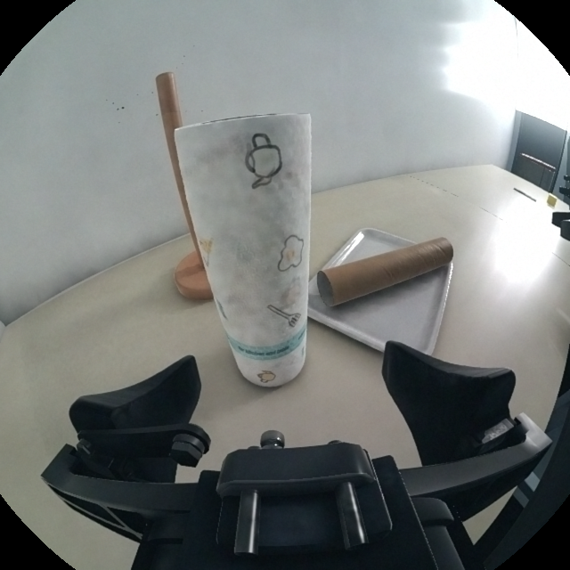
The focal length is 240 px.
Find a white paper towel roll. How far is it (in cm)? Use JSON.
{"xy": [265, 191], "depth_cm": 11.5}
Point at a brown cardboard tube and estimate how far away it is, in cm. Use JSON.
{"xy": [441, 254], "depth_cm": 33.8}
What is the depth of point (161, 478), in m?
0.062
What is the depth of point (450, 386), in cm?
6.5
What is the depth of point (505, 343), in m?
0.245
